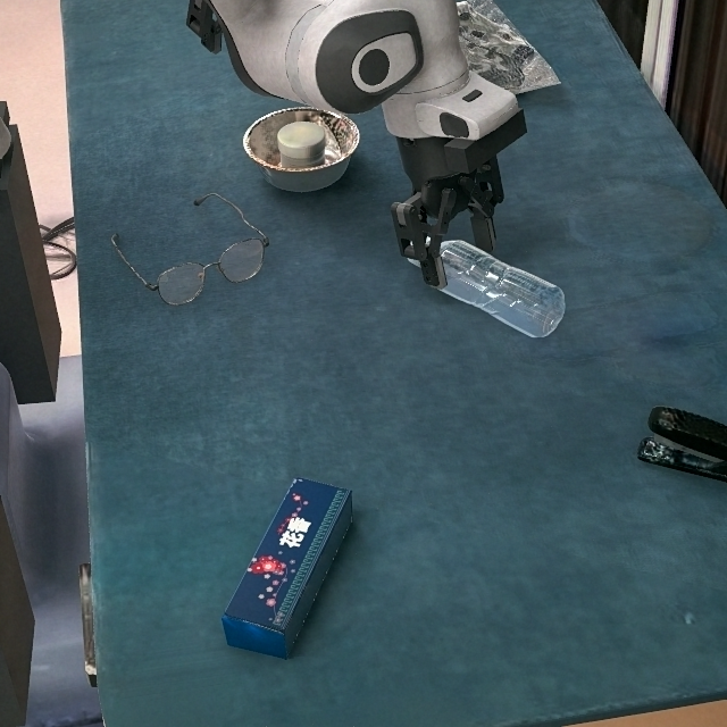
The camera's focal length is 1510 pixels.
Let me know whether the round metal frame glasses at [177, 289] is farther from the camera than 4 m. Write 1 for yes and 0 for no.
0
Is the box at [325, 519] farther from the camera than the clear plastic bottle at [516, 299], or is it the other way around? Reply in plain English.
Checking the box at [325, 519] against the clear plastic bottle at [516, 299], the farther from the camera turns out to be the clear plastic bottle.
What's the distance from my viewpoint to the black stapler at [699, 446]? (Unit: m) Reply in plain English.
In this image, the depth of the black stapler at [699, 446] is roughly 1.33 m.
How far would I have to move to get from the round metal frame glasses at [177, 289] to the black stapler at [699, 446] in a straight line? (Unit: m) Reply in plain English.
The vector from the round metal frame glasses at [177, 289] to the black stapler at [699, 446] has a length of 0.55 m.
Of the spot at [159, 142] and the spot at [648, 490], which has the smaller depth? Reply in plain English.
The nearer to the camera, of the spot at [159, 142] and the spot at [648, 490], is the spot at [648, 490].
